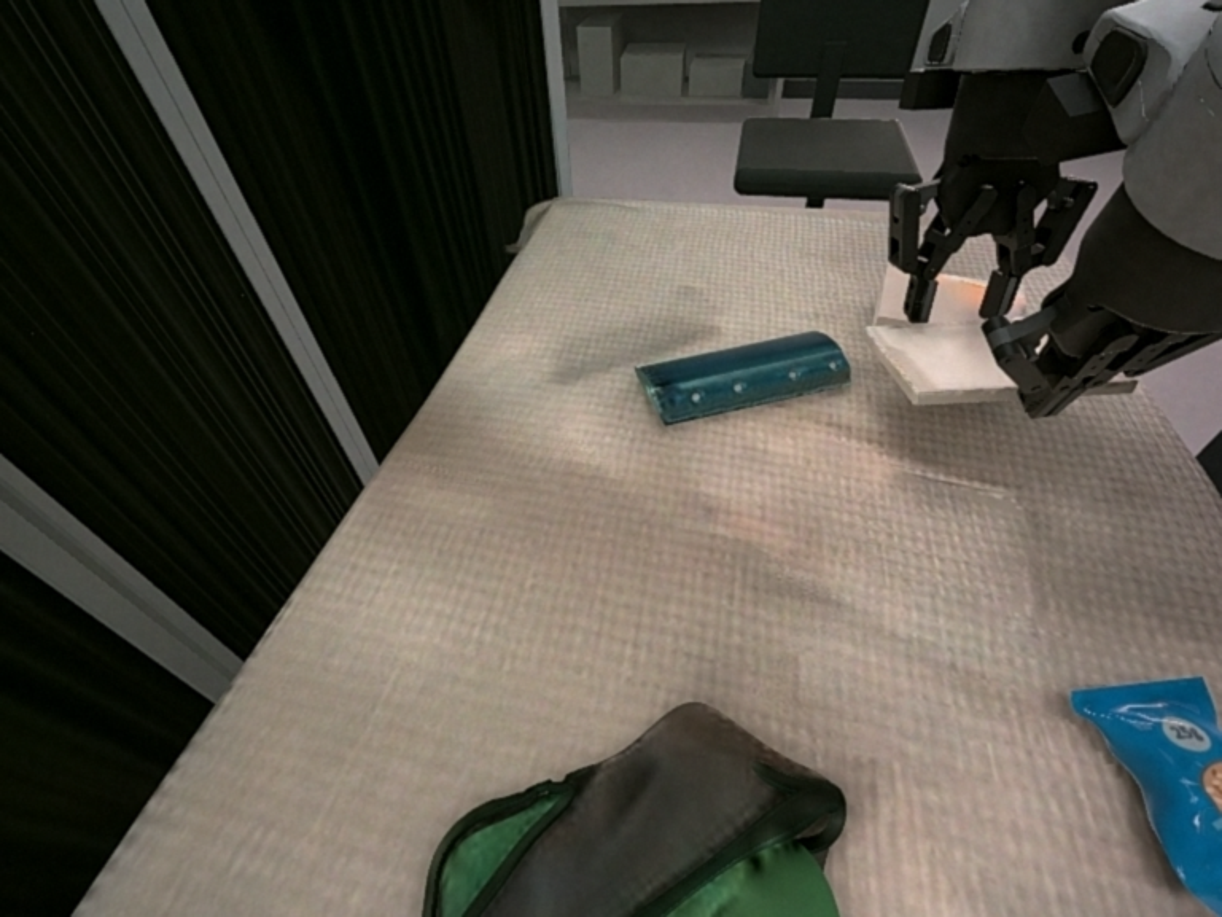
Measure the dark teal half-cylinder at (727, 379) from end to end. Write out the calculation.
Actual span ≈ 17.3 cm
Opposite edges: (649, 396), (844, 354)
Span in pixels = √((844 - 649)² + (396 - 354)²) = 199 px
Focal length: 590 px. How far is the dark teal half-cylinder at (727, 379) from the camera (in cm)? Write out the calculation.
Distance = focal length × actual span / span in pixels = 590 × 17.3 / 199 = 51.3 cm
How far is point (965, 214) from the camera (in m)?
0.412
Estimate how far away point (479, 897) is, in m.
0.259
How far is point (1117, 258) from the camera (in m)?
0.245
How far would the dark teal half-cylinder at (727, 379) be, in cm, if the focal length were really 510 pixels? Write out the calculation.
Distance = focal length × actual span / span in pixels = 510 × 17.3 / 199 = 44.3 cm
